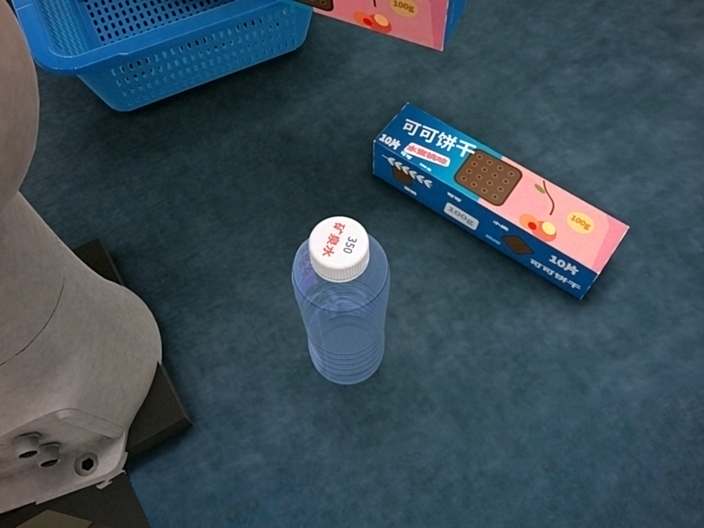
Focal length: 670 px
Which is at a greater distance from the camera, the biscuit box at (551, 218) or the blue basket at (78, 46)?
That's the blue basket.

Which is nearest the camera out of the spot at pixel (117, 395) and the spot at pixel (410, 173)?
It looks like the spot at pixel (117, 395) is nearer.

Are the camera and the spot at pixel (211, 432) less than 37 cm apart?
no

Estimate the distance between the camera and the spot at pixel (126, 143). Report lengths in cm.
Looks like 62 cm.

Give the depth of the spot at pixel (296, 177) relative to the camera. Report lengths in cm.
Around 60 cm.

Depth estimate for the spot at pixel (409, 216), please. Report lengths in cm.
Estimated at 58 cm.

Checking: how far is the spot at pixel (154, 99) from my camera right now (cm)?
The spot at pixel (154, 99) sits about 63 cm away.

